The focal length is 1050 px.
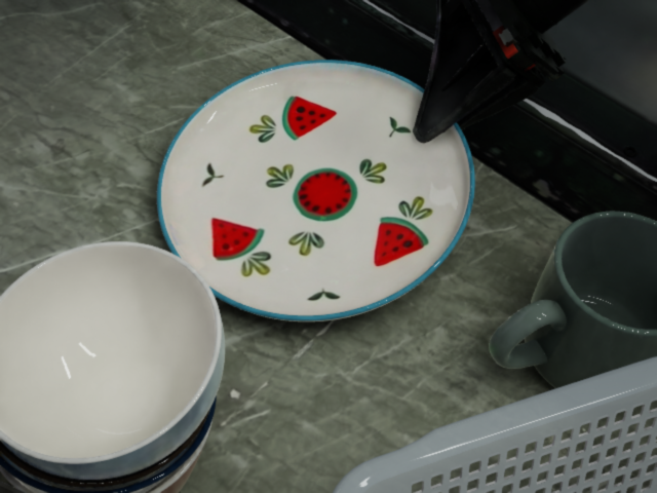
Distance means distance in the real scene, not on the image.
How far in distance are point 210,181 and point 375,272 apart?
133mm

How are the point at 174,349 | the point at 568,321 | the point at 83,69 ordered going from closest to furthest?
the point at 174,349 → the point at 568,321 → the point at 83,69

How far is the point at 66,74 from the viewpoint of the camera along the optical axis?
0.772m

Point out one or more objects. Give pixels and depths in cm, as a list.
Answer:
- white plate (273, 230): 68.1 cm
- light grey plastic bin (600, 400): 51.8 cm
- bowl (144, 356): 54.8 cm

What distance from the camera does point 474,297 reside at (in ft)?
2.232

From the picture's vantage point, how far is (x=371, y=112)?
0.727 metres

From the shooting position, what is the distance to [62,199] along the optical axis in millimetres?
701

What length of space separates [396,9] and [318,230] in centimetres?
24.9

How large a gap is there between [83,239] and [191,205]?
0.239ft

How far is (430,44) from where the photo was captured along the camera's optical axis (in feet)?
2.688

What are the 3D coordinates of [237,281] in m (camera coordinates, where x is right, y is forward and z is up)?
(-0.057, 0.659, -0.022)

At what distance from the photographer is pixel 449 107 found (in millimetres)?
697

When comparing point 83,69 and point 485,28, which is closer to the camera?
point 485,28

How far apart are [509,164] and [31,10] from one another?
383mm

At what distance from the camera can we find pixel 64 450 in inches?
20.03

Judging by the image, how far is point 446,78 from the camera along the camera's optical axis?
0.701 meters

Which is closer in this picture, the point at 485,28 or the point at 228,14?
the point at 485,28

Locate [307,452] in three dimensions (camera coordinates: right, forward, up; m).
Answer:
(-0.012, 0.605, -0.118)
